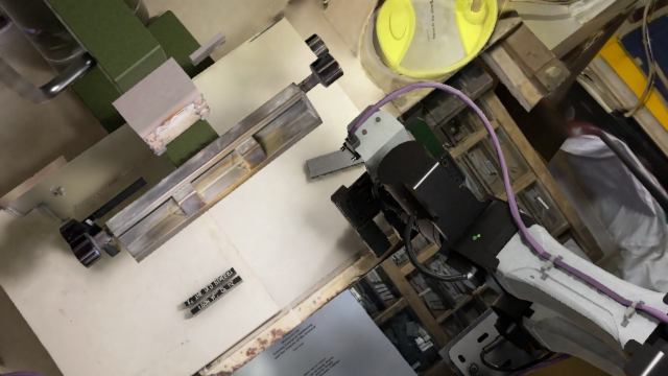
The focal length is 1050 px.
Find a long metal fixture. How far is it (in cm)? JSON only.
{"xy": [232, 164], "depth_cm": 115.9}
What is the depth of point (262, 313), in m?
1.249
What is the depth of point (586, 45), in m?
1.684
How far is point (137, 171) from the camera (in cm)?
128.3
